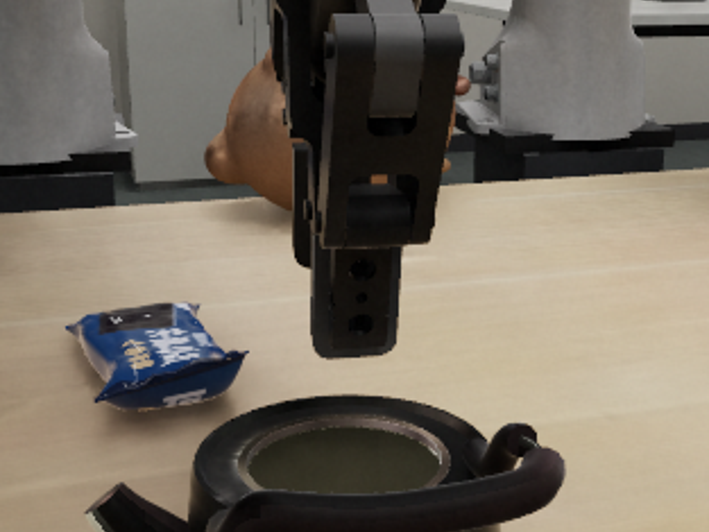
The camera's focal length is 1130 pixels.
[request] ok so point column 526, row 259 and point column 352, row 148, which one is further away from the camera in this shot
[reply] point column 526, row 259
[request] between the blue snack packet at pixel column 175, row 347 and point column 485, row 530 which is further from camera
[reply] the blue snack packet at pixel column 175, row 347
[request] What is the distance between the blue snack packet at pixel column 175, row 347 and point column 485, row 530, measured point to point?
[reply] 8.7 inches
[request] Please give distance of point column 71, row 460 from point column 352, row 148.
[reply] 9.7 inches
[request] When you look at this picture and think about how far things are from the camera, which would you say is nearer, point column 39, row 23 or point column 26, row 381?
[reply] point column 26, row 381
